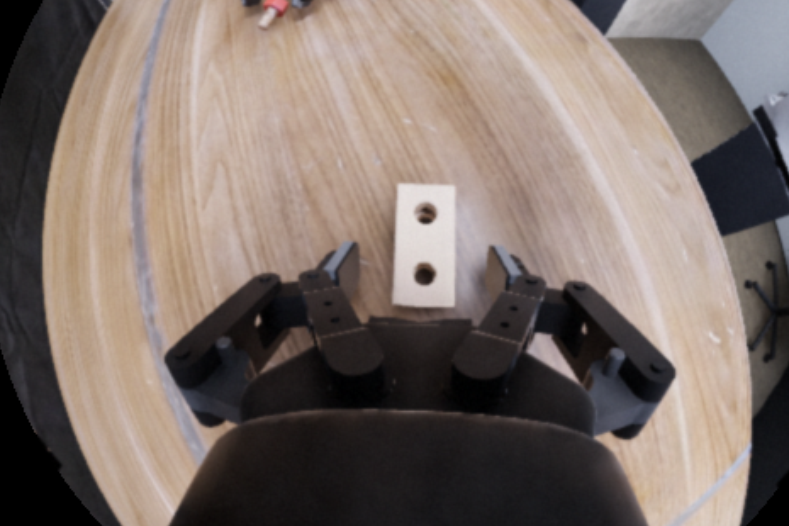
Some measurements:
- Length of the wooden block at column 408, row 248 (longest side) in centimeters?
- It's 6.1 cm long.
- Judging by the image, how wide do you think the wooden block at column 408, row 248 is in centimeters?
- 2.9 cm, roughly.
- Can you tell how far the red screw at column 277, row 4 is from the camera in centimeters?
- 21.1 cm or so.
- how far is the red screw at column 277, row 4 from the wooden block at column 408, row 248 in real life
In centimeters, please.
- 26.3 cm
